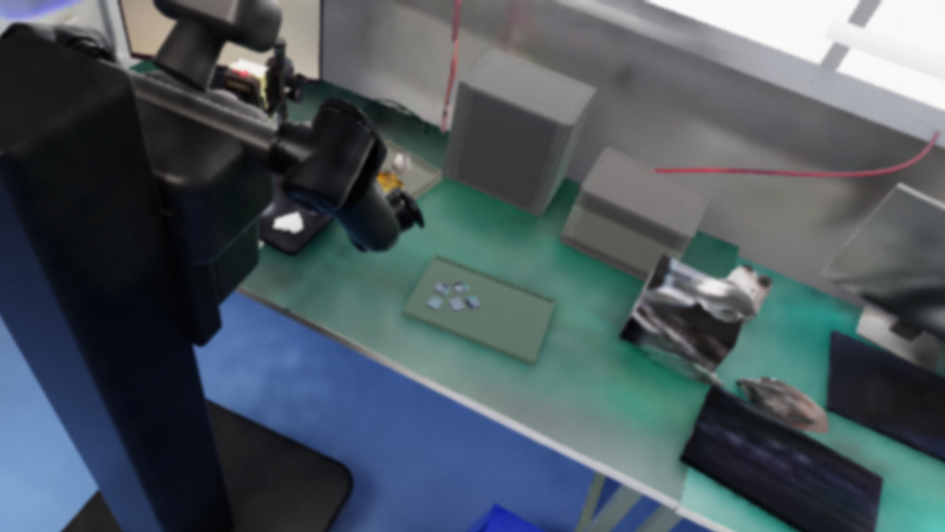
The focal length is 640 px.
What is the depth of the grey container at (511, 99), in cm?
159.2
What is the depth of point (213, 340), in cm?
225.1
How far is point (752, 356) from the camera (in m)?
1.541
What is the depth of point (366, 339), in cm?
138.1
